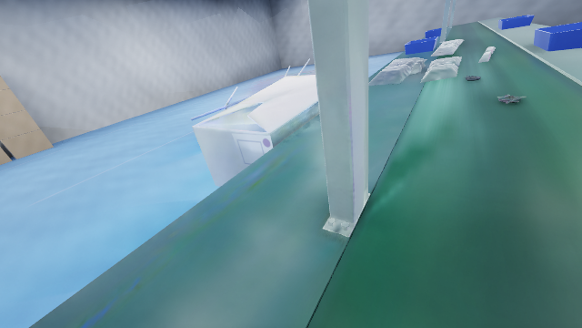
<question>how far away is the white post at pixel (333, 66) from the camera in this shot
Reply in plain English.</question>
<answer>Looks like 20.6 cm.</answer>
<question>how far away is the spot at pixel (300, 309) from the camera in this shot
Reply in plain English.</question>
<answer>Looks like 21.1 cm.</answer>
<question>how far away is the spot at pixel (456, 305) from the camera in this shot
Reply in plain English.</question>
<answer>Looks like 19.2 cm.</answer>
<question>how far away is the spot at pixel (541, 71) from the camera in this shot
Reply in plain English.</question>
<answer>Looks like 72.3 cm.</answer>
